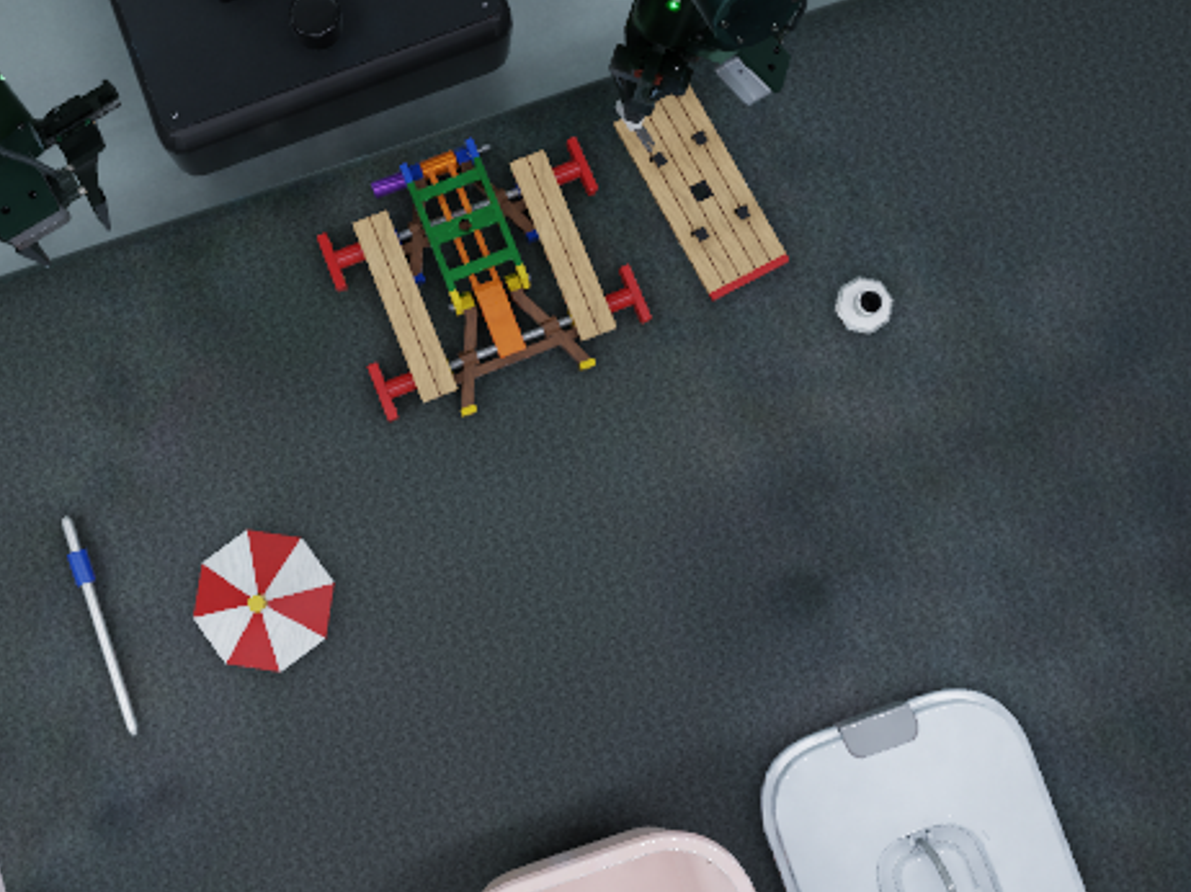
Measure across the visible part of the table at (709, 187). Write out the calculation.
Actual size ≈ 7.5 cm
Endpoints: (663, 213), (739, 171)
Size in the image = √((739 − 663)² + (213 − 171)²) = 87 px
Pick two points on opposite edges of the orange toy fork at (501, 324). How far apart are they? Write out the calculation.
Actual size ≈ 6.2 cm
Endpoints: (486, 283), (513, 353)
Size in the image = √((513 − 486)² + (353 − 283)²) = 75 px
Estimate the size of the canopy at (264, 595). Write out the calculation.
Actual size ≈ 11.1 cm
Endpoints: (253, 667), (274, 533)
Size in the image = √((274 − 253)² + (667 − 533)²) = 136 px
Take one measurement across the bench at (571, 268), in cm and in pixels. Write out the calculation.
Actual size ≈ 16.4 cm
Endpoints: (526, 157), (599, 335)
Size in the image = √((599 − 526)² + (335 − 157)²) = 192 px
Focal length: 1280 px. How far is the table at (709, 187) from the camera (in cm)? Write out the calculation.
Depth = focal length × actual size / size in the image = 1280 × 7.5 / 87 = 110.3 cm
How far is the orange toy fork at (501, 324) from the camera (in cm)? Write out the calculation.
Depth = focal length × actual size / size in the image = 1280 × 6.2 / 75 = 105.8 cm
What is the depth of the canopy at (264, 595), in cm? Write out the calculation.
Depth = focal length × actual size / size in the image = 1280 × 11.1 / 136 = 104.5 cm
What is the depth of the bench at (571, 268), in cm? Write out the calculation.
Depth = focal length × actual size / size in the image = 1280 × 16.4 / 192 = 109.3 cm
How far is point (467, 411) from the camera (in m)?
1.071
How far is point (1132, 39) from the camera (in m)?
1.110
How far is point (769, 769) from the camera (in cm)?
104.9
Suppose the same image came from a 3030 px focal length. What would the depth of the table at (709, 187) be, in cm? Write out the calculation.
Depth = focal length × actual size / size in the image = 3030 × 7.5 / 87 = 261.2 cm
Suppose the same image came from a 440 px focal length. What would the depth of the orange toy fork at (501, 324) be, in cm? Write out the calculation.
Depth = focal length × actual size / size in the image = 440 × 6.2 / 75 = 36.4 cm
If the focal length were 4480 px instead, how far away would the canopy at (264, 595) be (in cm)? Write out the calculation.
Depth = focal length × actual size / size in the image = 4480 × 11.1 / 136 = 365.6 cm
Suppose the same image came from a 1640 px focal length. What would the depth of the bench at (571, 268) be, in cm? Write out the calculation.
Depth = focal length × actual size / size in the image = 1640 × 16.4 / 192 = 140.1 cm
